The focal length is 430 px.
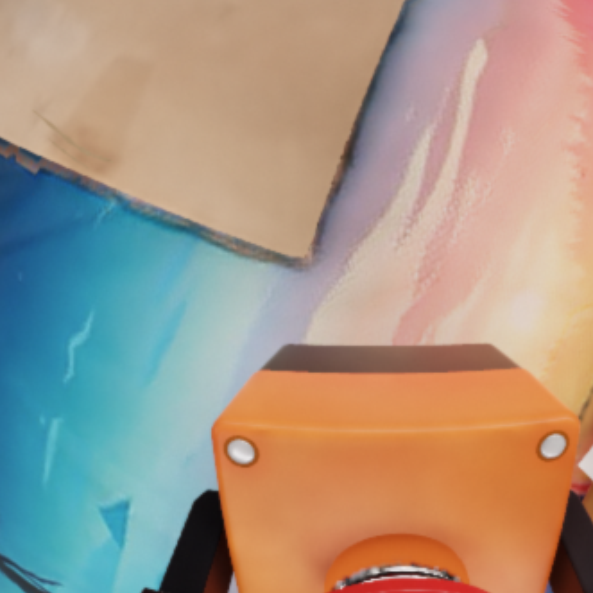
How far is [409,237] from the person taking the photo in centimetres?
18.6

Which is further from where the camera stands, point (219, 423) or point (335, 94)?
point (335, 94)

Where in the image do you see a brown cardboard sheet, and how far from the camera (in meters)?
[221, 90], 0.183 meters

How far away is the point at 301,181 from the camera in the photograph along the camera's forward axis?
0.603 ft

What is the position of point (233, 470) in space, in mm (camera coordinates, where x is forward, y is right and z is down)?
(80, -13, 34)

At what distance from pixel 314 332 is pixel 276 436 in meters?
0.12

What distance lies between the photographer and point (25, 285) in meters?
0.23

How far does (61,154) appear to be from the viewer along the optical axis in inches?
8.01

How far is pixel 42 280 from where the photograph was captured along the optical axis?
224mm

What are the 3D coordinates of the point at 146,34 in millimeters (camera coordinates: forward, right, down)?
(185, -84, -128)

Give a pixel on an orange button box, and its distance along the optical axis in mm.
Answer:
(430, 592), 53 mm

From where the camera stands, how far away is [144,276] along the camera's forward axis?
8.31 inches

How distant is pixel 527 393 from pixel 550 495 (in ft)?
0.07

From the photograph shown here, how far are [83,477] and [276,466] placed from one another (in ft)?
0.73

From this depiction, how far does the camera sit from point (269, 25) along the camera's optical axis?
17.6cm

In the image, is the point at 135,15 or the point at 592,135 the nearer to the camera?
the point at 592,135

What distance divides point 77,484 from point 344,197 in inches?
9.46

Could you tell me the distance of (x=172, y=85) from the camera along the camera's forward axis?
0.19 meters

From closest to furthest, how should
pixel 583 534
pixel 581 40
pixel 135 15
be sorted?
pixel 583 534 < pixel 581 40 < pixel 135 15
